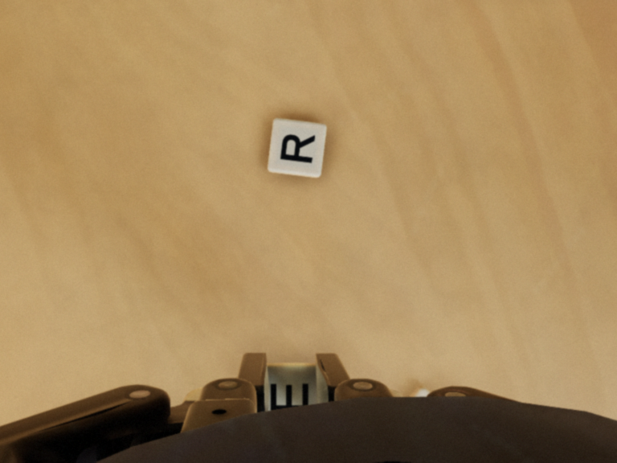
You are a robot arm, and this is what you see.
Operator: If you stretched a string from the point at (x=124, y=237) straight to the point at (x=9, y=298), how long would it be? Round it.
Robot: 0.05 meters
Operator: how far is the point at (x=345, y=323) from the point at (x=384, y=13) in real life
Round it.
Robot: 0.11 meters
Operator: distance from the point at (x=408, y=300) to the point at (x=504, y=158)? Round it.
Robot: 0.06 meters
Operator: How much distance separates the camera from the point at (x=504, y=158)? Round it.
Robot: 0.20 meters
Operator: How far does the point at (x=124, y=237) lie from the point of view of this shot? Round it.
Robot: 0.19 meters
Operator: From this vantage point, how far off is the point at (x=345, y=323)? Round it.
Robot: 0.19 meters
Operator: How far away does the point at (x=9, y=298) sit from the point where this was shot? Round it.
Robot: 0.18 meters
